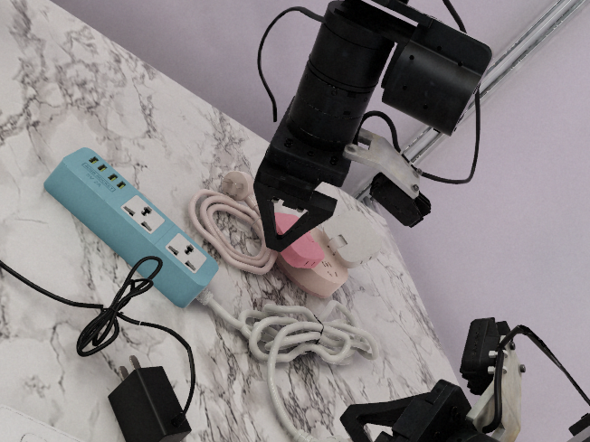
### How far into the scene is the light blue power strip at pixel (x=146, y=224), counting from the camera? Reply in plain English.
That's 58.1 centimeters.

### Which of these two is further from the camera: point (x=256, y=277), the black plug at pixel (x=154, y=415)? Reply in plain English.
That's point (x=256, y=277).

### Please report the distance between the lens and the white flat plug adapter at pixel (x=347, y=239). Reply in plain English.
It's roughly 81.2 centimeters from the lens.

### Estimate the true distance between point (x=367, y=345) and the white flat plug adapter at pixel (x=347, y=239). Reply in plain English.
It's about 14.3 centimeters.

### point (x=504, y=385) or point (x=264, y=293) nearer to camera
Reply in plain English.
Point (x=504, y=385).

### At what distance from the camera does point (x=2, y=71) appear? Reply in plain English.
Maybe 64.8 centimeters.

